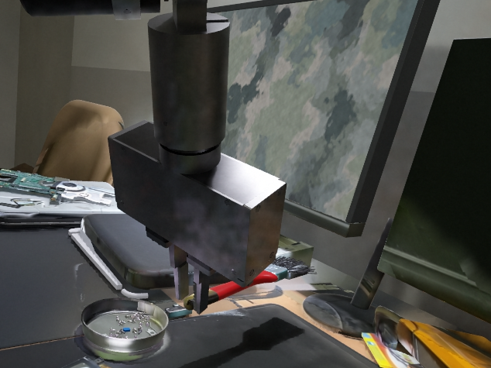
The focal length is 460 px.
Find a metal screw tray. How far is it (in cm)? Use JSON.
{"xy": [96, 316], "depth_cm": 51.0}
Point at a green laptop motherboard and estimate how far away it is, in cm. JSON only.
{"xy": [25, 184], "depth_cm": 87.7}
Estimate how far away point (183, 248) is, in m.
0.372
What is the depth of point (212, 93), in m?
0.297
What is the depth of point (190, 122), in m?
0.303
